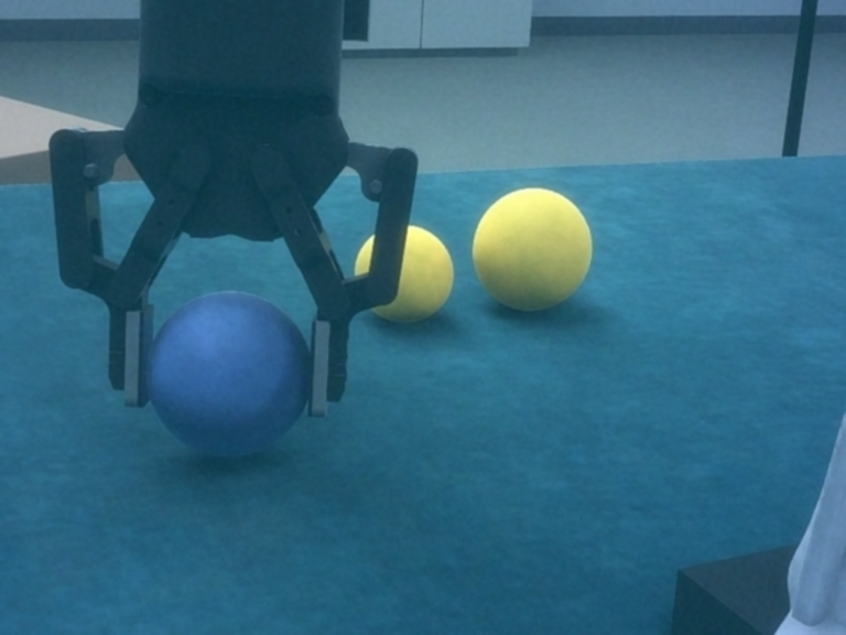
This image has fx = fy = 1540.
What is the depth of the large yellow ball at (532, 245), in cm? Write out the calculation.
Real size ≈ 6.2 cm
Edge pixels: (532, 188), (532, 310)
Size in pixels = 310 - 188 = 122 px
Distance = focal length * real size / size in pixels = 1540 * 6.2 / 122 = 78.3 cm
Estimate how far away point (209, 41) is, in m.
0.540
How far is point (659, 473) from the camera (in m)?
0.617
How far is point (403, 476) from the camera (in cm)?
60.1
